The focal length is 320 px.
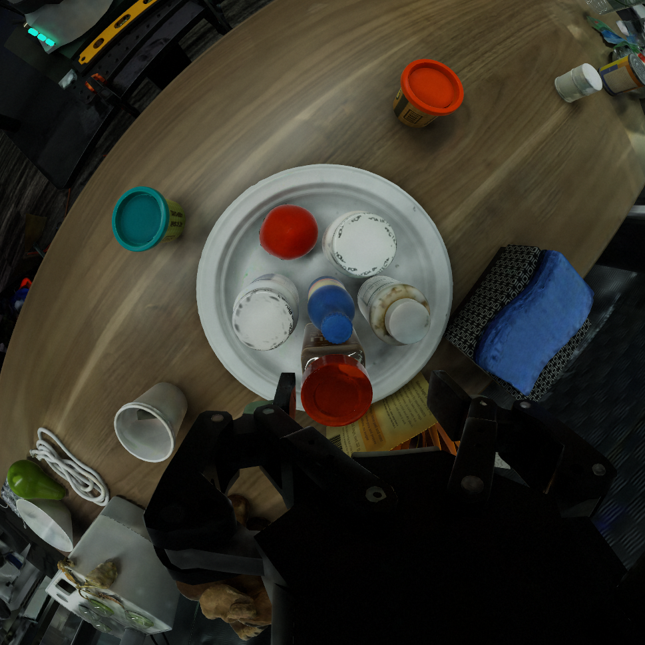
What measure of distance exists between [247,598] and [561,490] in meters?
0.265

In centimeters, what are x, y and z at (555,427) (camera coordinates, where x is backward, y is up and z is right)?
(-9.3, -4.0, 8.7)

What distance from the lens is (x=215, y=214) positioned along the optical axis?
0.257m

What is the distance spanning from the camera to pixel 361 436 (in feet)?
0.872

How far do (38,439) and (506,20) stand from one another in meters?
0.827

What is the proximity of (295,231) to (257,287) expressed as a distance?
0.048 meters

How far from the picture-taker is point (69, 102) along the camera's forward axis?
0.328m

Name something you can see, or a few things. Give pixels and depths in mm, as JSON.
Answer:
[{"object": "spirit level", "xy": [114, 32], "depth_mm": 279}, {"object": "white bowl", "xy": [55, 525], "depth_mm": 338}, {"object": "blue sponge", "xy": [560, 287], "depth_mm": 199}]

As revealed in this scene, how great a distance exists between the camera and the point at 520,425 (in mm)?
108

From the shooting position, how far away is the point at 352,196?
0.807 ft

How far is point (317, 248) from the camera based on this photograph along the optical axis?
0.874ft

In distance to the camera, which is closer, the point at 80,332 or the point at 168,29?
the point at 80,332

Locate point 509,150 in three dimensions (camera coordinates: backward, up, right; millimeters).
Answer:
(-248, 172, 188)

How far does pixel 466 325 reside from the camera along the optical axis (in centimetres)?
25.2

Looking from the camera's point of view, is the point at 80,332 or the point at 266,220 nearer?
the point at 266,220

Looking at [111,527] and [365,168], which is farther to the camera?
[111,527]

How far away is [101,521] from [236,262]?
0.368 metres

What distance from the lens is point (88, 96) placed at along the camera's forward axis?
12.64 inches
